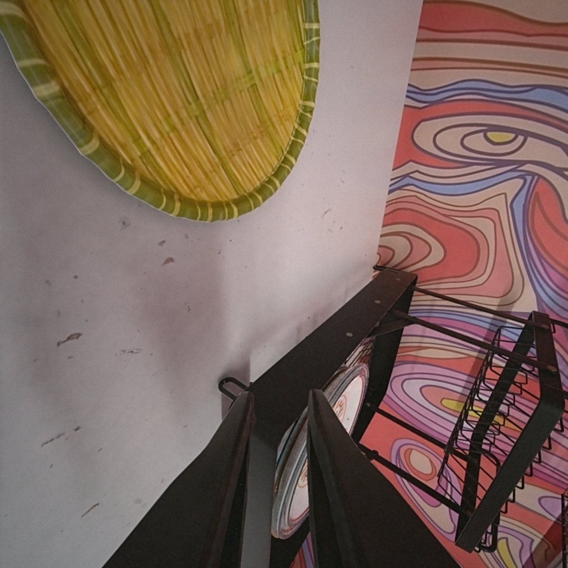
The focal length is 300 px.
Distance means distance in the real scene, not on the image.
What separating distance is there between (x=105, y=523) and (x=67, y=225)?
0.656 ft

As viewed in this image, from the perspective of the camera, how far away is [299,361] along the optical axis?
0.28 meters

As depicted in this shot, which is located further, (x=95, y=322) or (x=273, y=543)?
(x=273, y=543)

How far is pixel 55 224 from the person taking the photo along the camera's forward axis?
0.425 feet

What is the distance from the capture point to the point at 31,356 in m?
0.14

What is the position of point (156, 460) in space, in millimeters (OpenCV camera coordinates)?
(-95, 132, 223)

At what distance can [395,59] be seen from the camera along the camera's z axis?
1.179ft

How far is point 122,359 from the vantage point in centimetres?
17.5

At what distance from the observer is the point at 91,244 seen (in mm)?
144

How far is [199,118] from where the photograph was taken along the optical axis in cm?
16.3

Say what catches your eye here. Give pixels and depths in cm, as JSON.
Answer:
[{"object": "black wire basket", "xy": [563, 527], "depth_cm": 44.3}, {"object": "black dish rack", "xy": [293, 376], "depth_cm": 26.4}]

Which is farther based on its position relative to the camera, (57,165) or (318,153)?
(318,153)

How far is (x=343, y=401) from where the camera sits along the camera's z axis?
376mm

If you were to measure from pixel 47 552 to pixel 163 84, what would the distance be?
0.863 ft

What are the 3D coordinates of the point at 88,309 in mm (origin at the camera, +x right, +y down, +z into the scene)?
(-99, 13, 151)

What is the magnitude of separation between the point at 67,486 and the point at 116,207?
0.16 metres

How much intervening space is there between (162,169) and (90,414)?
141mm

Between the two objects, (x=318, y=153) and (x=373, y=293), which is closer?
(x=318, y=153)
